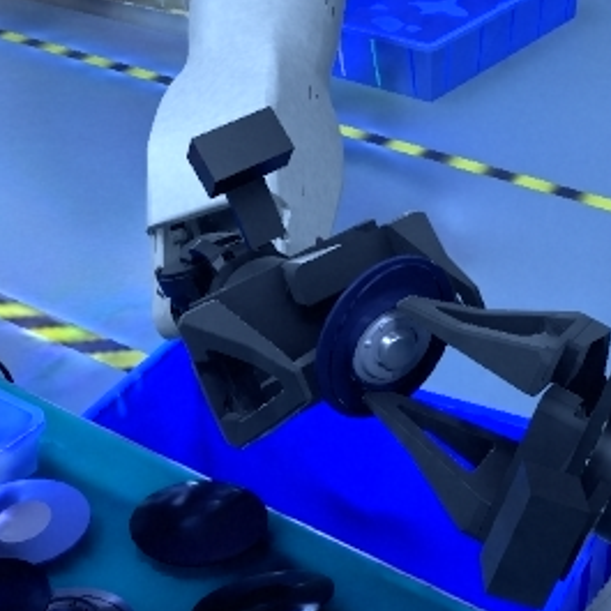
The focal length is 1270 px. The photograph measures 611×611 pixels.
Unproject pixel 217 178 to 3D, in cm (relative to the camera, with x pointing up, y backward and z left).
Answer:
(5.9, -59.4, 4.0)

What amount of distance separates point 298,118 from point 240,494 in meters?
0.226

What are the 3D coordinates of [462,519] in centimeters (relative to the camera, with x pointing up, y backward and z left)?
(-8.8, -52.1, -6.4)

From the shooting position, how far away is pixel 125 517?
781 mm

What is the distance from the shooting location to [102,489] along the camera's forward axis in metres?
0.804

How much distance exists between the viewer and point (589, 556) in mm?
1188

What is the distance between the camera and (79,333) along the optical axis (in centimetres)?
220.4

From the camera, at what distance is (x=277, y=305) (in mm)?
622

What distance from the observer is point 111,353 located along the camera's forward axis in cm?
214.3

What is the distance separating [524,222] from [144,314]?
72.6 centimetres

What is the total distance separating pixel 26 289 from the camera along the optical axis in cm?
234.0

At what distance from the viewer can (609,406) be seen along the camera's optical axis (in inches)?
18.95

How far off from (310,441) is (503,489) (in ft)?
3.361

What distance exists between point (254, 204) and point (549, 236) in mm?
1774

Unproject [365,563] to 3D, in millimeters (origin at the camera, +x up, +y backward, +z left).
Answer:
(-146, -726, -34)

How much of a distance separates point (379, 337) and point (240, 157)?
115 millimetres

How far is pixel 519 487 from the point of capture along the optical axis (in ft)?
1.445
